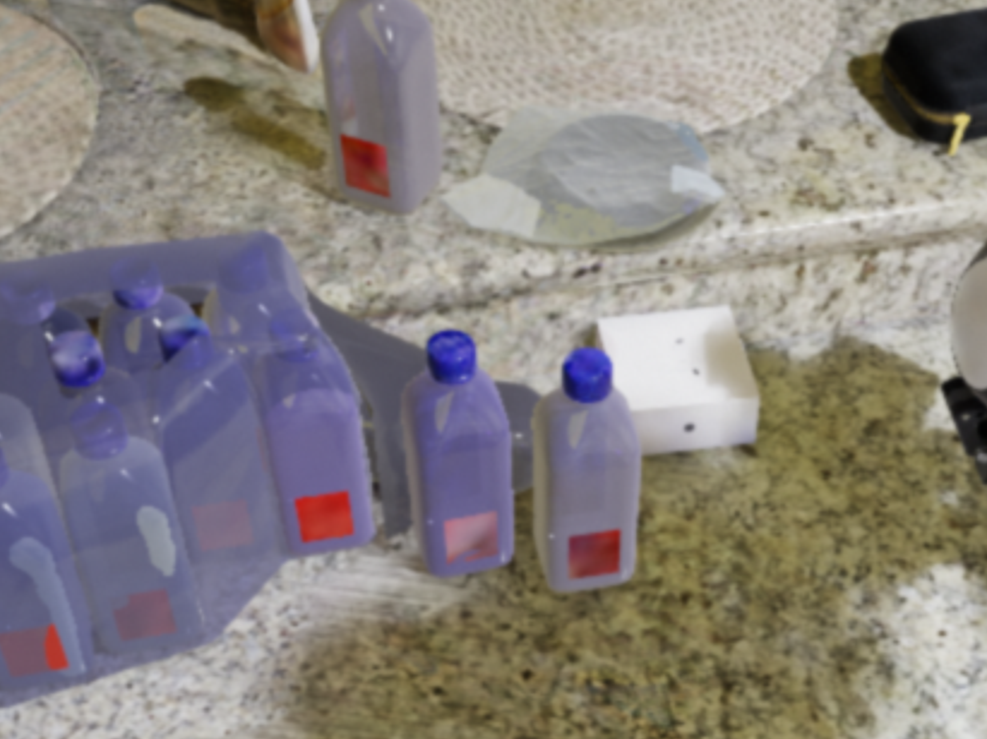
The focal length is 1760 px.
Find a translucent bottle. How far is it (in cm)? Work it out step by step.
Location: (375, 140)
Edges: (326, 104), (438, 96)
Apparent size = √((438 - 326)² + (104 - 96)²) = 112 px
Real size ≈ 7.5 cm
Depth = focal length · real size / apparent size = 1760 · 7.5 / 112 = 117.9 cm
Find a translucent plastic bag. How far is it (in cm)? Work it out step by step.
Location: (541, 178)
Edges: (478, 173), (717, 186)
Apparent size = √((717 - 478)² + (186 - 173)²) = 239 px
Real size ≈ 17.4 cm
Depth = focal length · real size / apparent size = 1760 · 17.4 / 239 = 128.1 cm
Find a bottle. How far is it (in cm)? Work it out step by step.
Location: (322, 509)
Edges: (274, 478), (364, 463)
Apparent size = √((364 - 274)² + (478 - 463)²) = 91 px
Real size ≈ 5.7 cm
Depth = focal length · real size / apparent size = 1760 · 5.7 / 91 = 110.2 cm
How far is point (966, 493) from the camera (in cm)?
124.8
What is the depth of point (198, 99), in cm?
130.6
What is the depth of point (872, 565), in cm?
119.9
